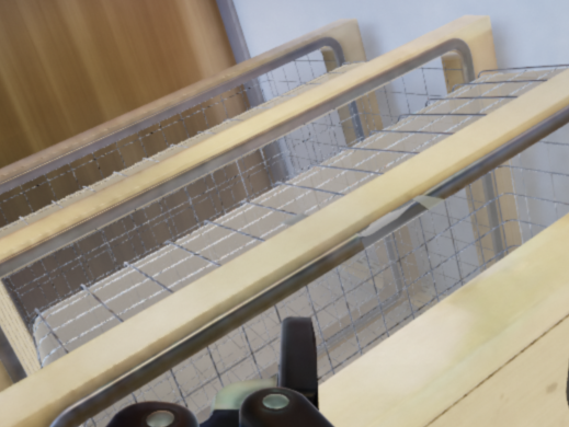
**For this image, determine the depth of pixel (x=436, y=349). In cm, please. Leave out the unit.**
27.1

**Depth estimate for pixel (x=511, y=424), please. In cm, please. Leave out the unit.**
29.0

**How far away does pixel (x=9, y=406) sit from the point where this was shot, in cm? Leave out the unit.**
32.1

